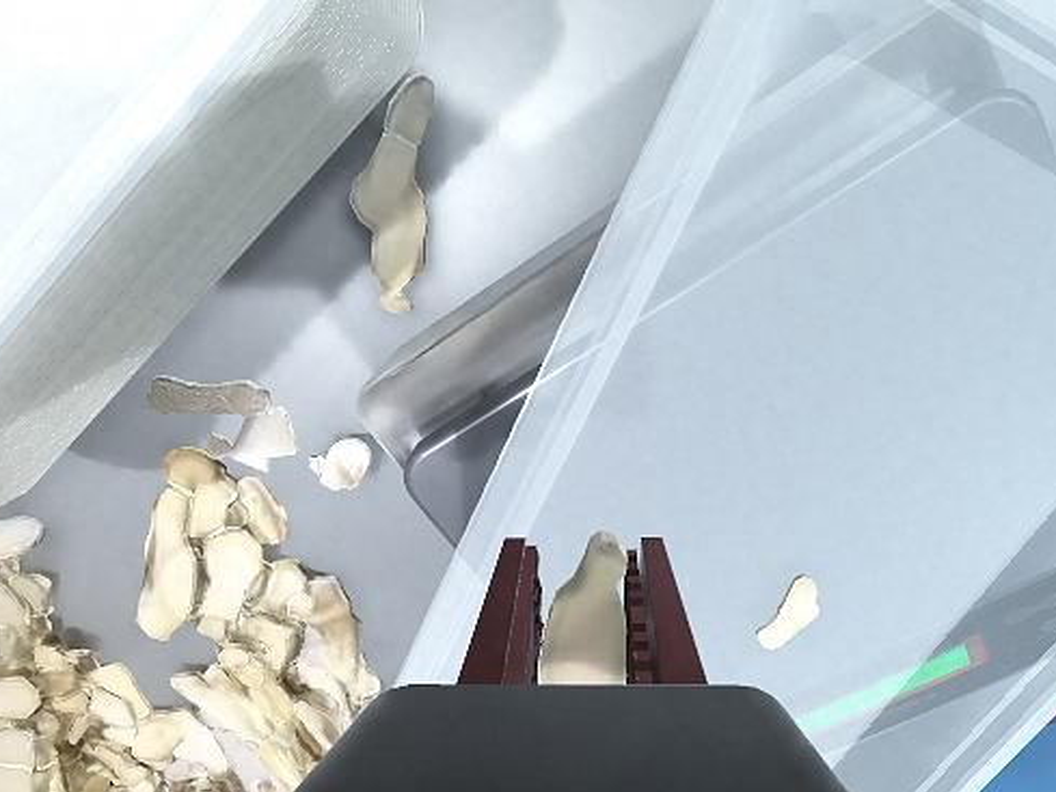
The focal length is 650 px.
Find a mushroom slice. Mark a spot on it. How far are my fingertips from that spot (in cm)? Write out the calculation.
Where the fingertips would meet: at (583, 591), depth ≈ 12.0 cm
Mushroom slice: at (391, 203), depth ≈ 22.8 cm
Ahead = object depth − fingertip depth = 22.8 − 12.0 = 10.8 cm
Right of the fingertips ≈ -6.8 cm
Down from the fingertips ≈ -11.0 cm
Total distance = √(ahead² + right² + down²) = √(10.8² + (-6.8)² + (-11.0)²) = 16.8 cm
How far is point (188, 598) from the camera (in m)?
0.281
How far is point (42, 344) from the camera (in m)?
0.147
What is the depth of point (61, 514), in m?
0.283
